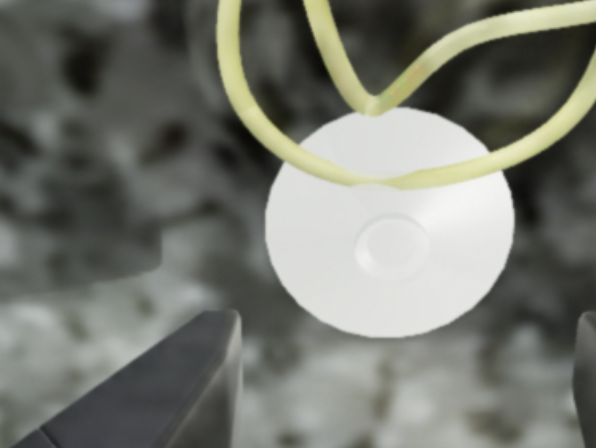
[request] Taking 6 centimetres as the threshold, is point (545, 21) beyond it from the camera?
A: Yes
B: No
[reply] A
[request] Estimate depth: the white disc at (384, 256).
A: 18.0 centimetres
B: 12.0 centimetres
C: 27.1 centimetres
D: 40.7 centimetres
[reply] B
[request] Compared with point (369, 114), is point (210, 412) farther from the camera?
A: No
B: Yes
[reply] A
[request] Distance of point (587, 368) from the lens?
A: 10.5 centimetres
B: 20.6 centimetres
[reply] A
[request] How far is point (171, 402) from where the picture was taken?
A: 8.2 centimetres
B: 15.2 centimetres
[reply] A
